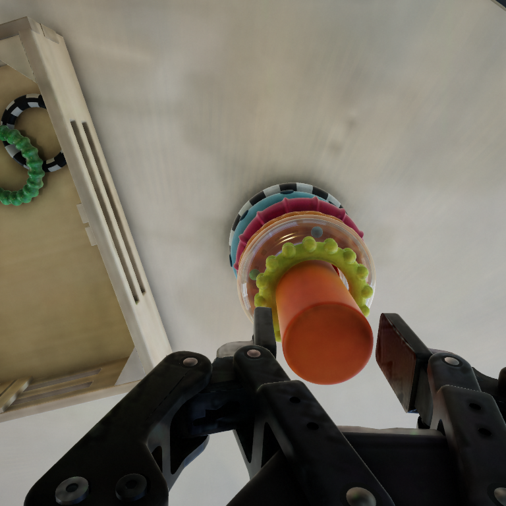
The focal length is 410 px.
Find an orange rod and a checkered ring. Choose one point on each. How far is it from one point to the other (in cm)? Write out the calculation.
Orange rod: at (317, 310), depth ≈ 17.1 cm
Checkered ring: at (37, 101), depth ≈ 32.0 cm
Offset across the image ≈ 24.1 cm
Depth offset = 32.0 − 17.1 = 14.9 cm
Straight-line distance = √(offset across the image² + depth offset²) = √(24.1² + 14.9²) = 28.3 cm
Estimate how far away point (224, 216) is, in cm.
35.6
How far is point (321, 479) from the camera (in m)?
0.072
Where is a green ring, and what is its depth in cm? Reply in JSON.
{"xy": [34, 182], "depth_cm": 32.9}
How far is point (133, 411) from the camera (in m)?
0.093
